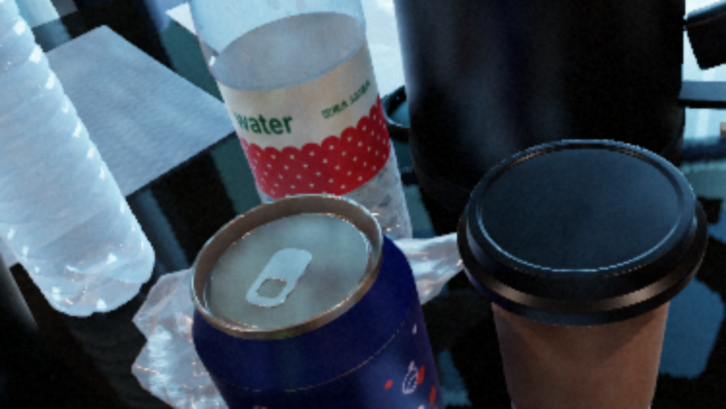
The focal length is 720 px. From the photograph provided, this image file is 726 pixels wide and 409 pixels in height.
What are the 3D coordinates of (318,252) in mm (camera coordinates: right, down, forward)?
(-12, 14, 199)

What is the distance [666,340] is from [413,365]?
13.9cm

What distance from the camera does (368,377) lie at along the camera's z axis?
0.606 feet

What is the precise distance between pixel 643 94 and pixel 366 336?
0.667 ft

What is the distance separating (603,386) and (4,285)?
0.25 m

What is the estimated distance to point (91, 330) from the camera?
366 millimetres

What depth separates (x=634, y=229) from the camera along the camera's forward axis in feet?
0.66

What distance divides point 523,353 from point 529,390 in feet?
0.07

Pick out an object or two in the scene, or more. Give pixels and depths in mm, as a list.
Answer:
- blue can [295, 371]: 178 mm
- small water bottle [103, 251]: 352 mm

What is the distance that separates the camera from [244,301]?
190 millimetres

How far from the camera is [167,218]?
430mm

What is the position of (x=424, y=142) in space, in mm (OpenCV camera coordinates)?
(32, -30, 370)

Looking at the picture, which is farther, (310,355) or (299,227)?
(299,227)

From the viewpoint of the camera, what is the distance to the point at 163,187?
0.46 metres

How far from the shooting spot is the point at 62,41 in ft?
2.26

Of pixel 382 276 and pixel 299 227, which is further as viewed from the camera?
pixel 299 227

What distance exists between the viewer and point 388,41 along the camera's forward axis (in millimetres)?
541
